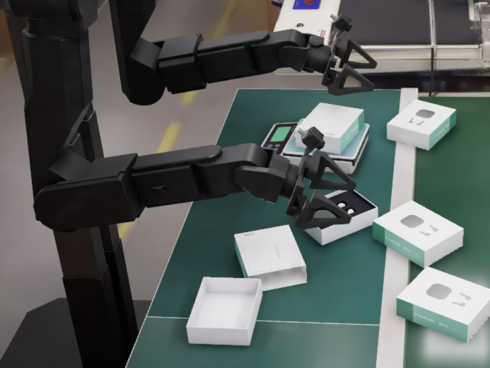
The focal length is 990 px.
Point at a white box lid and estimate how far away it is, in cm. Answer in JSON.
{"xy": [216, 320], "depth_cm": 157.9}
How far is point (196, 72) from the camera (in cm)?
200.6
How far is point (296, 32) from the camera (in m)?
2.005
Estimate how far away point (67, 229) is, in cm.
163.1
